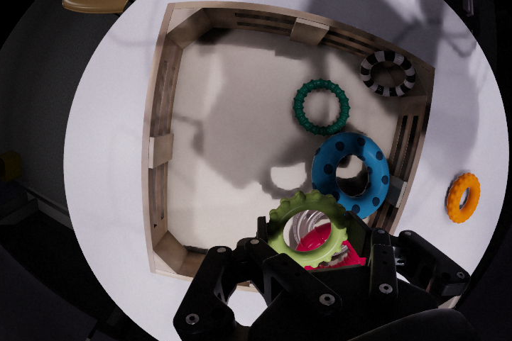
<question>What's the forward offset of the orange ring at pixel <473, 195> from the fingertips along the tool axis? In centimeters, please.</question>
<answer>5.7 cm in the pointing direction.</answer>
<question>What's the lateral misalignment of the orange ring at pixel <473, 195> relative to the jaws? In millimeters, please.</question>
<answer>321 mm right to line up with the orange ring at pixel <473, 195>.</answer>
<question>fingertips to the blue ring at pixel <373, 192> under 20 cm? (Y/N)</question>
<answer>Y</answer>
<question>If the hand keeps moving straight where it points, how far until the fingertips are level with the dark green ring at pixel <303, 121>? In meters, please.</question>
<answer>Approximately 0.062 m.</answer>
